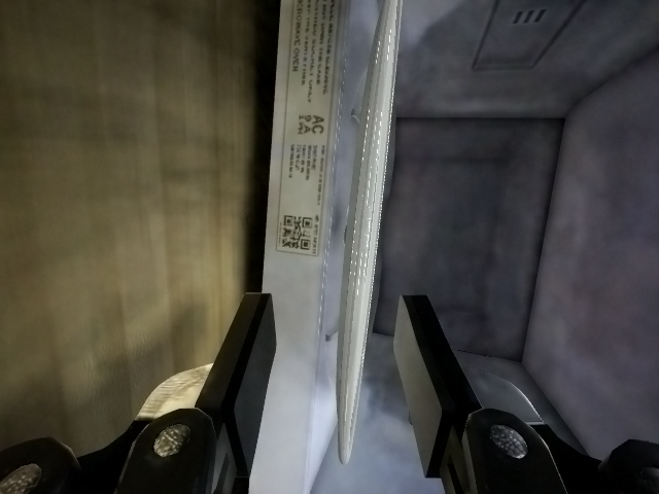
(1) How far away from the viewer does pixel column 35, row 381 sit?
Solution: That's 3.0 inches.
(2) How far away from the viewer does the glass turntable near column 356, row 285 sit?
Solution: That's 2.8 inches.
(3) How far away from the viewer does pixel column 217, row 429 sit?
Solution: That's 2.1 inches.
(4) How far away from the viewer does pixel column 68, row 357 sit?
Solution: That's 3.3 inches.
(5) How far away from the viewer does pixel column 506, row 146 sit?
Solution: That's 13.4 inches.
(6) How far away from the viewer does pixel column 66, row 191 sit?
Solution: That's 3.1 inches.
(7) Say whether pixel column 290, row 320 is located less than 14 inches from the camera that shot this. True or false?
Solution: true
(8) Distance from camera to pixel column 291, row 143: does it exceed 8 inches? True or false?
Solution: false
